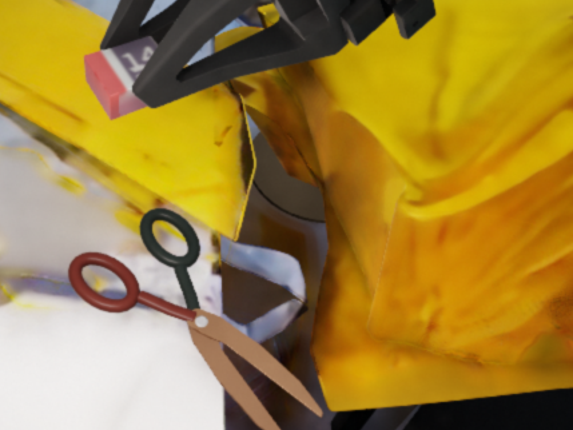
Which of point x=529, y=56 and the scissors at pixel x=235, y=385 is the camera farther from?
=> Point x=529, y=56
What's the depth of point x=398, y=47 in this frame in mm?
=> 500 mm
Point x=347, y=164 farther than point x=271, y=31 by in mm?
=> 261 mm
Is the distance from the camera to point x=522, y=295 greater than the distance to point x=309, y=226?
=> No
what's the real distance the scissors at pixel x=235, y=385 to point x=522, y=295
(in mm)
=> 246 mm
